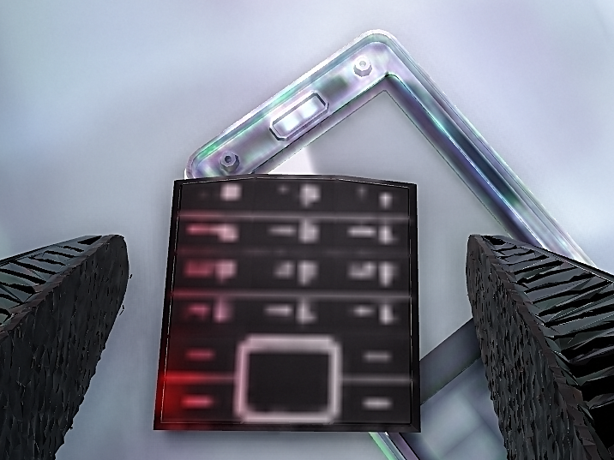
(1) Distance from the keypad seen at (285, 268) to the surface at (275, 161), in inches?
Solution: Approximately 1.0 in.
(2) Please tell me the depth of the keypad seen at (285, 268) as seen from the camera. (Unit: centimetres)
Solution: Approximately 14.4 cm.
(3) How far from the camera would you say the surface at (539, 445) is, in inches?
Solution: Approximately 3.5 in.
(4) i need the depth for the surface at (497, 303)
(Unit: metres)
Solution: Approximately 0.109 m.
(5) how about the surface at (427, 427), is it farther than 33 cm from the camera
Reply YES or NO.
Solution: NO.
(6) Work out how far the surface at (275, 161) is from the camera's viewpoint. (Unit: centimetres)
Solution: Approximately 15.6 cm.
